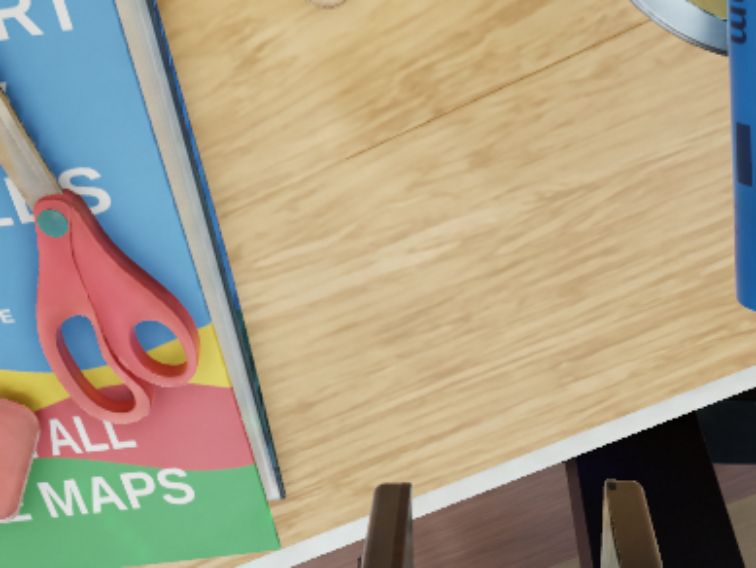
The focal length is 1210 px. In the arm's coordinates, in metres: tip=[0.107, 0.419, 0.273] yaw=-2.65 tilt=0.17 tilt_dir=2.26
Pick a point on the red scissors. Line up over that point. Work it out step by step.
Red scissors: at (90, 286)
Going straight down, the gripper lands at: (474, 99)
Gap right in the picture ≈ -0.121 m
Gap up in the picture ≈ -0.042 m
Picture right, in the arm's axes = (cos(yaw), sin(yaw)) = (cos(-2.65), sin(-2.65)) = (-0.882, -0.472)
Picture up, in the arm's axes = (-sin(yaw), cos(yaw)) = (0.472, -0.882)
Move = gap right · picture right + gap up · picture up = -0.121 · (-0.882, -0.472) + (-0.042) · (0.472, -0.882) = (0.087, 0.094) m
Goal = tip + move = (0.107, 0.419) + (0.087, 0.094) = (0.194, 0.513) m
Length of the move = √(0.087² + 0.094²) = 0.128 m
Already lined up (within 0.02 m)? 0.128 ≥ 0.02, so no
